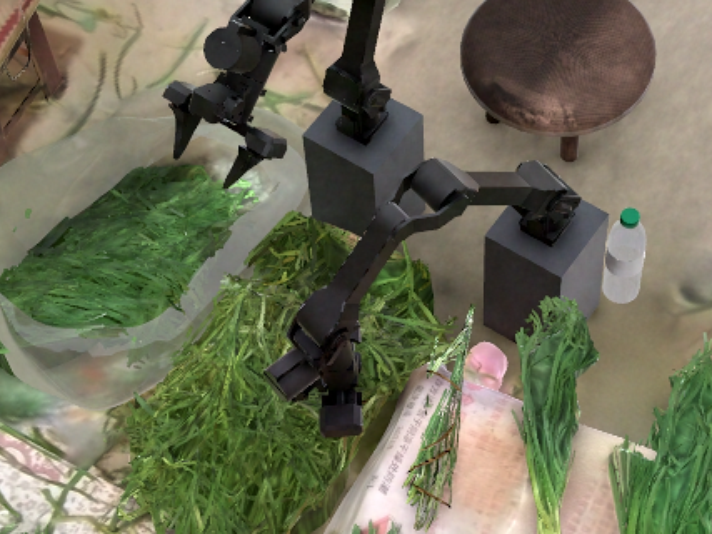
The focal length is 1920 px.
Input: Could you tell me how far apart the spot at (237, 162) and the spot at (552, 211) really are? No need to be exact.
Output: 0.5 meters
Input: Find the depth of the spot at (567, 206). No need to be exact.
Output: 2.9 meters
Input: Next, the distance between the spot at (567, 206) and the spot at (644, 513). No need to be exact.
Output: 0.5 meters
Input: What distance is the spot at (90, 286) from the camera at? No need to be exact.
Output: 3.2 meters
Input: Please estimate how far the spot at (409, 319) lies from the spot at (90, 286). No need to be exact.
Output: 0.5 meters
